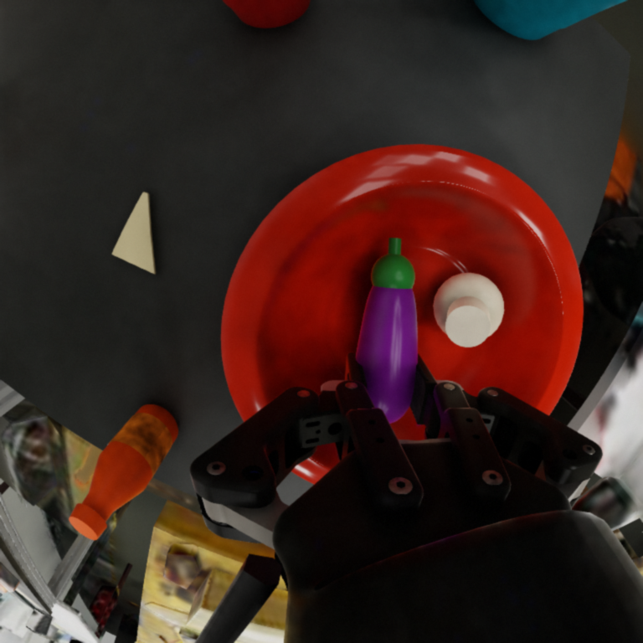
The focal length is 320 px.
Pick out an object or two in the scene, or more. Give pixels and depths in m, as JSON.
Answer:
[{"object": "orange bottle", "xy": [136, 461], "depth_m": 0.149}, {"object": "white toy", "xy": [475, 305], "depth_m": 0.136}, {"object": "purple toy eggplant", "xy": [382, 334], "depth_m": 0.140}]

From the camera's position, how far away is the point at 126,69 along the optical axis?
13.1cm

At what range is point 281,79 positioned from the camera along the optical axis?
0.452 ft

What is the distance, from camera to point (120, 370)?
7.59 inches

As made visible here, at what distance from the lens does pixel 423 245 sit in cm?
16.1

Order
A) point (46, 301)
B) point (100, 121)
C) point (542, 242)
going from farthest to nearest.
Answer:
point (46, 301) > point (100, 121) > point (542, 242)

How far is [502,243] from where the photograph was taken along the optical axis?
131 mm

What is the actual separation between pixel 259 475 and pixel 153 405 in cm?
15.3

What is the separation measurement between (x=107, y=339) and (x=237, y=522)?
0.173 m

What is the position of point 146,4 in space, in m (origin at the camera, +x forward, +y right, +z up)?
(0.114, -0.116, 0.211)

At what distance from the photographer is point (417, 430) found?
0.578ft

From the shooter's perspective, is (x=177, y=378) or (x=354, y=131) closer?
(x=354, y=131)

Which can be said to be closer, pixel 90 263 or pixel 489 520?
pixel 489 520

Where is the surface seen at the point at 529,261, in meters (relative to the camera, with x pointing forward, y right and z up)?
(0.126, 0.097, 0.028)

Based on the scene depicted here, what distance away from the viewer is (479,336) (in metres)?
0.139

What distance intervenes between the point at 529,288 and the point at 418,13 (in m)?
0.171

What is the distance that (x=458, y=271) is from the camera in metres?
0.165

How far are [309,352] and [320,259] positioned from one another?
0.172ft
